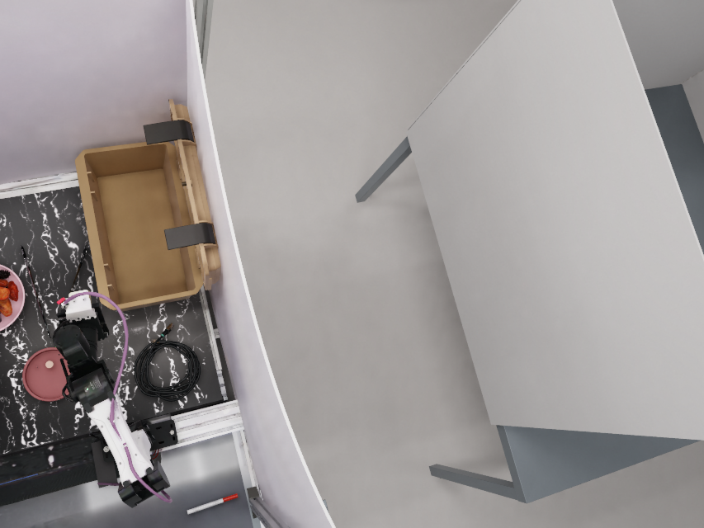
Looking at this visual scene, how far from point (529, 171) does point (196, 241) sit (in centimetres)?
85.8

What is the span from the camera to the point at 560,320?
1599mm

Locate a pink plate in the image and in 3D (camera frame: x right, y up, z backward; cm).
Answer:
[18, 306], at (-92.0, -11.7, -165.0)

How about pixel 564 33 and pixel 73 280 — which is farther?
pixel 73 280

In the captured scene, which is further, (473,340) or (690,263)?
(473,340)

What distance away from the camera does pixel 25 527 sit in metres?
1.559

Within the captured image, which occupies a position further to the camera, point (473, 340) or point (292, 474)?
point (473, 340)

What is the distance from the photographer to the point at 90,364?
1269 millimetres

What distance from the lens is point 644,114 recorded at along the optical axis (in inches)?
48.21

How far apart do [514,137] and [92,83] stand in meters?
1.043

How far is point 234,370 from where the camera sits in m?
1.702

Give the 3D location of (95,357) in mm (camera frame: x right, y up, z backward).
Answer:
(-558, -203, -1306)

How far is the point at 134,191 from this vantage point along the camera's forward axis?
181.6 cm

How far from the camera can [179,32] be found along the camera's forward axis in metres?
1.253

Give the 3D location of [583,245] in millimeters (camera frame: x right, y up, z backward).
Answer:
(542, 44, -1461)

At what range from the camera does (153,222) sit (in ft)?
5.945

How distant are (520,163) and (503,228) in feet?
0.696

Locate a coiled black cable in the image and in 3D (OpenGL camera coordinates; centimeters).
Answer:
(156, 344), at (-56.3, -23.2, -173.9)

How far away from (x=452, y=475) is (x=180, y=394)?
1.239 metres

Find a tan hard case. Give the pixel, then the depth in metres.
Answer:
(132, 226), 1.793 metres
